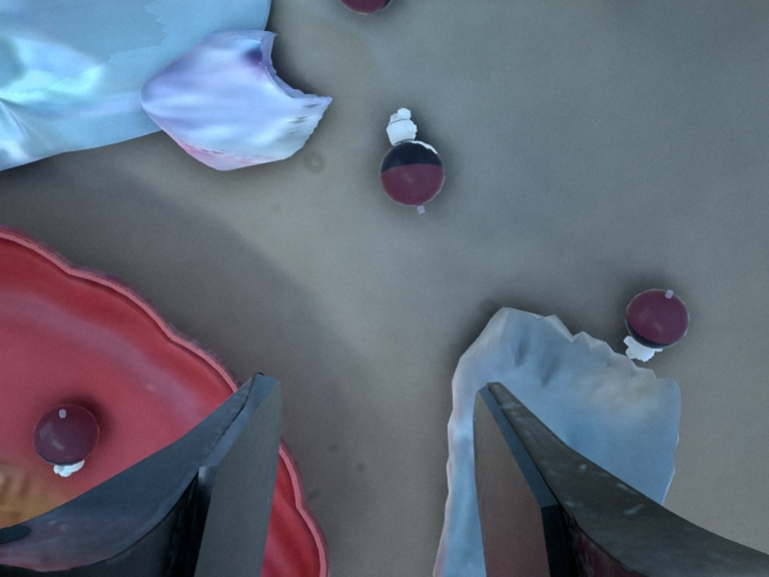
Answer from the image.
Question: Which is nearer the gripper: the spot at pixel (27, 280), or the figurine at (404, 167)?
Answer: The figurine at (404, 167).

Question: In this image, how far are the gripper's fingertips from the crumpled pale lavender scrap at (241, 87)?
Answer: 4.4 in.

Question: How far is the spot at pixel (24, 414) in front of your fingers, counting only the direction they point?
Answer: 2.1 in.

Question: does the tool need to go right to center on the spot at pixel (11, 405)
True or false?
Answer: False.

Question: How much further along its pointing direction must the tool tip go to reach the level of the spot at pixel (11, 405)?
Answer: 2.1 in.

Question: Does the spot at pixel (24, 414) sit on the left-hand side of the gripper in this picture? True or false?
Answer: True.

